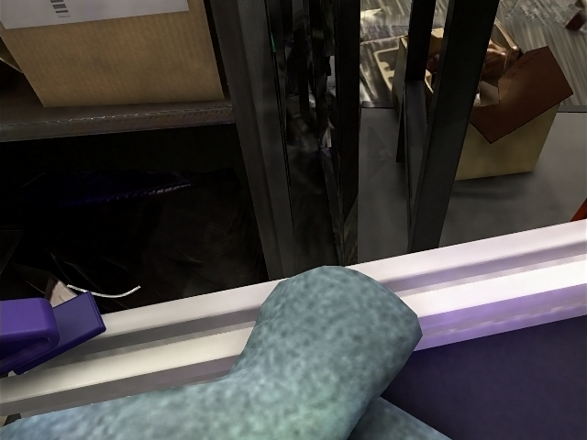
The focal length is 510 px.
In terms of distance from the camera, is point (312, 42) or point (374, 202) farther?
point (374, 202)

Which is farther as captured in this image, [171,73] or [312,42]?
[312,42]

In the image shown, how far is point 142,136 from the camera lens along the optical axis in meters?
1.106

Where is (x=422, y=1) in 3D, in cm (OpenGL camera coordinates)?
(28.0, 47.5, -110.4)

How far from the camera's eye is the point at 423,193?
82.0 centimetres

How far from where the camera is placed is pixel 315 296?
140 mm

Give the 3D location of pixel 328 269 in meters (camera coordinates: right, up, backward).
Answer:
(0.010, -0.014, -0.146)

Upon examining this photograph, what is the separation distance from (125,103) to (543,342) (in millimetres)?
566

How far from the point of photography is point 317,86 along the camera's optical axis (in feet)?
4.187

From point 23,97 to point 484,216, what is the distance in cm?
110.0

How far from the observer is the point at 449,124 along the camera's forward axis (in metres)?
0.707

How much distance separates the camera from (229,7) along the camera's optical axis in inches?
19.84

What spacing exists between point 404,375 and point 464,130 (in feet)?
1.981

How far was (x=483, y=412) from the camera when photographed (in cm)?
16.2

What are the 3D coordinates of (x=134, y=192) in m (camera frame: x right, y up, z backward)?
(-0.261, 0.044, -0.833)

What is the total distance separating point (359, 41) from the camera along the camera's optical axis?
64.1cm

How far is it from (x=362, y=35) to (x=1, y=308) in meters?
1.945

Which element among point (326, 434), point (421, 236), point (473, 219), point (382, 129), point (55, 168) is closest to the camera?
point (326, 434)

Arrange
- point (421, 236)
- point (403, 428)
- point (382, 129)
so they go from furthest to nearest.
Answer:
point (382, 129) → point (421, 236) → point (403, 428)

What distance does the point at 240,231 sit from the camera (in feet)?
2.807

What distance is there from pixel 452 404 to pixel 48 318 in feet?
0.425

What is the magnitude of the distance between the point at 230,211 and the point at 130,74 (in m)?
0.295
